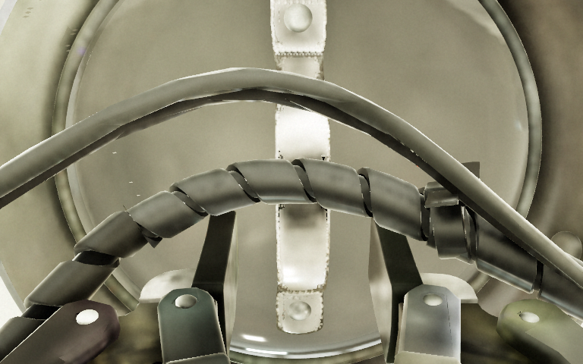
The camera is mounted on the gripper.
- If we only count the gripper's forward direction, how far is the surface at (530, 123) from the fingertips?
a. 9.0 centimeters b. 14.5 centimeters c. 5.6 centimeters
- c
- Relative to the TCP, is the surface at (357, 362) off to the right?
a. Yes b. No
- a
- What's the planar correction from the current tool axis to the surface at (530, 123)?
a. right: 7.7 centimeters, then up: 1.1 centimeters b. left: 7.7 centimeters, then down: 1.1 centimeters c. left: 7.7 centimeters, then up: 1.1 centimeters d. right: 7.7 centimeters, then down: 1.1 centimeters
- a
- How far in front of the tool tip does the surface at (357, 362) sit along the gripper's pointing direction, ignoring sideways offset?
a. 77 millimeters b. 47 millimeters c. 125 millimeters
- b
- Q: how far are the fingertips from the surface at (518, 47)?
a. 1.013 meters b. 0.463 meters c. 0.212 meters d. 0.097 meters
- d
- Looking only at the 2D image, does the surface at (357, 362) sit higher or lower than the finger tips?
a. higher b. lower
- b
